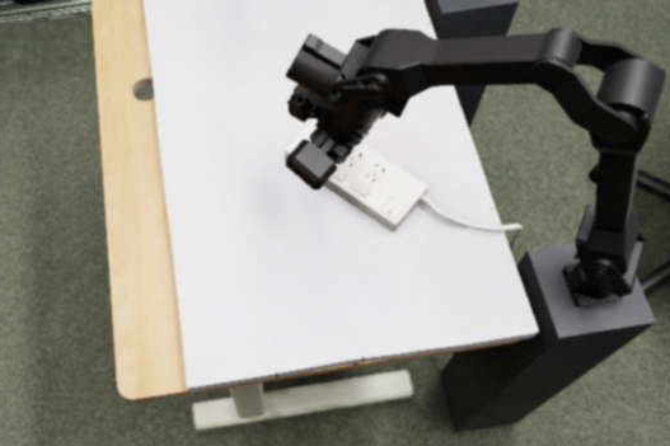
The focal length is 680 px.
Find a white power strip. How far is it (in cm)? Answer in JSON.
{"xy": [369, 179], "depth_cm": 105.7}
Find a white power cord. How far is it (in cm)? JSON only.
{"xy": [432, 206], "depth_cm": 104.2}
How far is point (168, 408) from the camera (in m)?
1.624
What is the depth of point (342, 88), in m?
0.801
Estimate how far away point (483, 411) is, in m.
1.373
